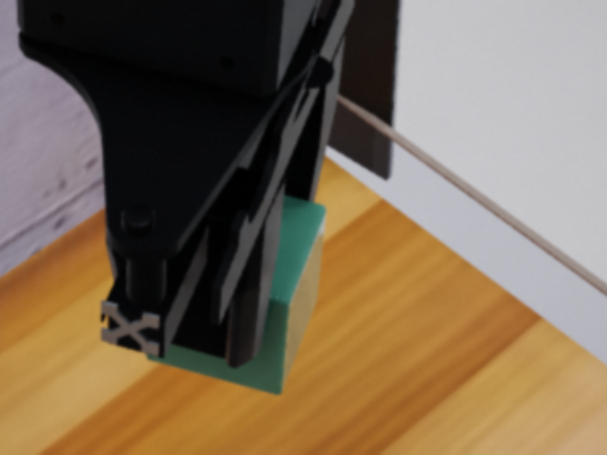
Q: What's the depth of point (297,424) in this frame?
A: 51.8 centimetres
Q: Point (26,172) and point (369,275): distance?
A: 10.2 centimetres
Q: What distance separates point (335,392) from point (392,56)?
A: 9.5 centimetres
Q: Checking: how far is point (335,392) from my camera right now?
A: 52.6 centimetres
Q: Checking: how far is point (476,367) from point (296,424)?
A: 5.4 centimetres
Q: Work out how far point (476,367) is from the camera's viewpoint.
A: 53.5 centimetres
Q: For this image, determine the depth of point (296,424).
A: 51.8 centimetres
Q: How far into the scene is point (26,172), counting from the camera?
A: 52.2 centimetres
